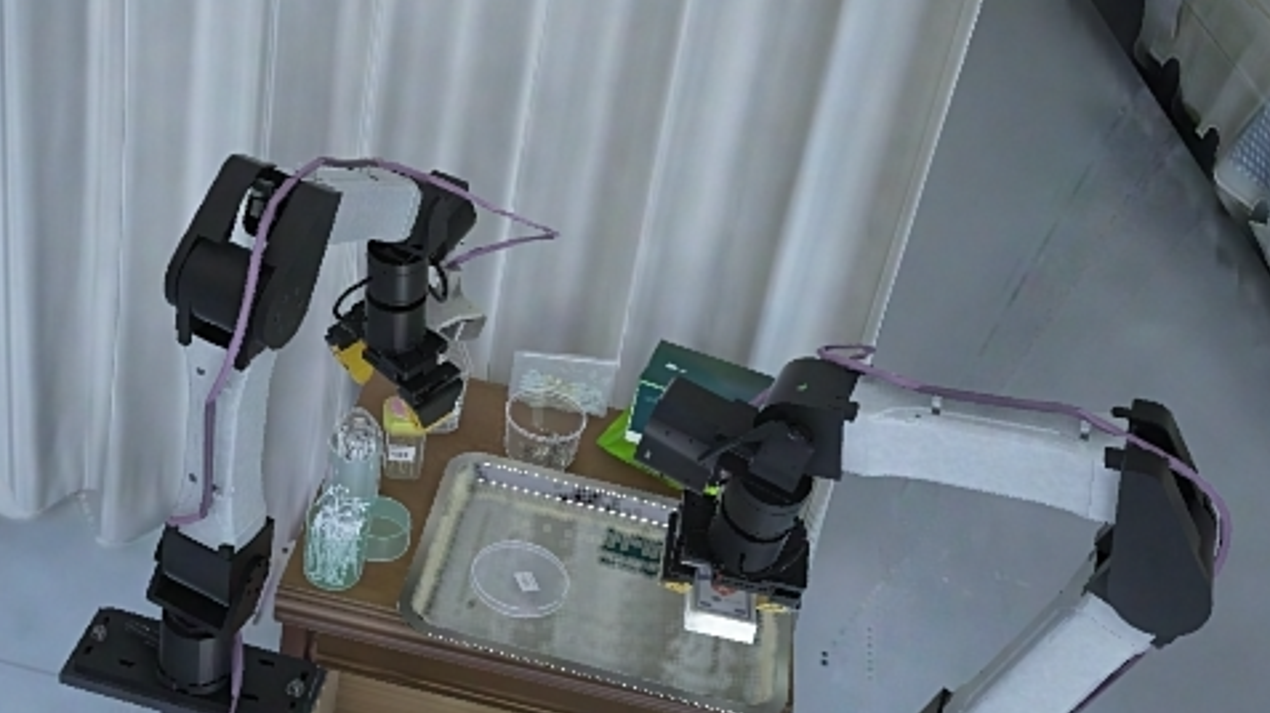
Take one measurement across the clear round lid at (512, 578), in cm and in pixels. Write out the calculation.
True size: about 9.3 cm
Opposite edges: (471, 578), (569, 578)
Size in the image = 569 - 471 = 98 px
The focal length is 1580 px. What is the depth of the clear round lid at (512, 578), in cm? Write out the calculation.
Depth = focal length * true size / size in the image = 1580 * 9.3 / 98 = 149.9 cm
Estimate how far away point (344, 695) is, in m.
1.613
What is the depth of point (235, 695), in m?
1.292
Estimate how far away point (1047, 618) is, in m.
1.107
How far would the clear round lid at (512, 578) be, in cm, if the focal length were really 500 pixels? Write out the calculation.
Depth = focal length * true size / size in the image = 500 * 9.3 / 98 = 47.4 cm
